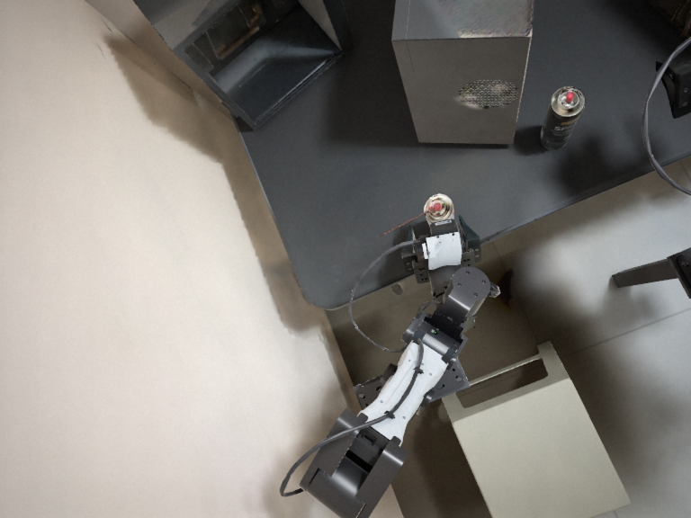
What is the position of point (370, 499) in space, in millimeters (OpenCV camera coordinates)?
(29, 281, 593)

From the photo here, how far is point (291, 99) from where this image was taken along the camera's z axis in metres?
1.10

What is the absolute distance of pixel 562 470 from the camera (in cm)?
113.0

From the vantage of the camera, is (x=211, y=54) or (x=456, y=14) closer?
(x=456, y=14)

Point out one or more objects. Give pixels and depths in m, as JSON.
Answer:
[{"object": "black spray can", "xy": [564, 122], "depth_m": 0.828}]

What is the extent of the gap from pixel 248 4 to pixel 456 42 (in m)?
0.52

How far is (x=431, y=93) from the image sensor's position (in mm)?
799

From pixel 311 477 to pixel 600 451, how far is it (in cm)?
79.8

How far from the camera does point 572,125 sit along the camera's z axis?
854 mm

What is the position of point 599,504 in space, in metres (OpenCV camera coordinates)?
(0.553, 0.535, 1.107)

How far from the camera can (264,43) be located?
1110 mm

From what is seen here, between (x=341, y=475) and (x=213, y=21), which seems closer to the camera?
(x=341, y=475)

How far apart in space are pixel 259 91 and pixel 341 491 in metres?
0.83

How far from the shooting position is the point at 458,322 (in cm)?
75.2

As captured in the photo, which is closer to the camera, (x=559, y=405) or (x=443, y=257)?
(x=443, y=257)

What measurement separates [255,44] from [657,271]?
1.06 metres

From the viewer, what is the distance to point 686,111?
2.096 feet

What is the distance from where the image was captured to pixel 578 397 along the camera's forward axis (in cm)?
113.9
